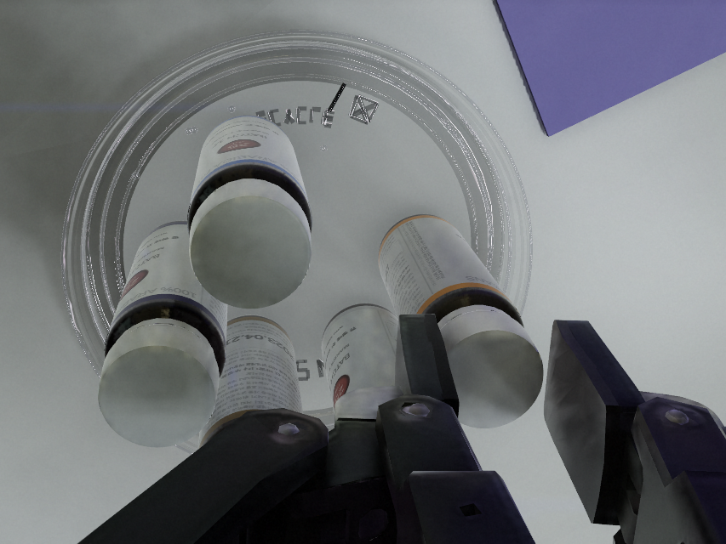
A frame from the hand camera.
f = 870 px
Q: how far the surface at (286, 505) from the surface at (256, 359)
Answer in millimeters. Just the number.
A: 97
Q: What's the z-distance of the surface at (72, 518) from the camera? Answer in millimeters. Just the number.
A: 256
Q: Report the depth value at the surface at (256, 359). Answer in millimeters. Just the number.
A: 210
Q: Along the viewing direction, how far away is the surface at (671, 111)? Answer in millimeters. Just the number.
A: 238
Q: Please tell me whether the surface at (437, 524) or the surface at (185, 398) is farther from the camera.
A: surface at (185, 398)
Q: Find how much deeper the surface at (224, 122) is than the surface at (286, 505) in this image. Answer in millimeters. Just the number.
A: 99
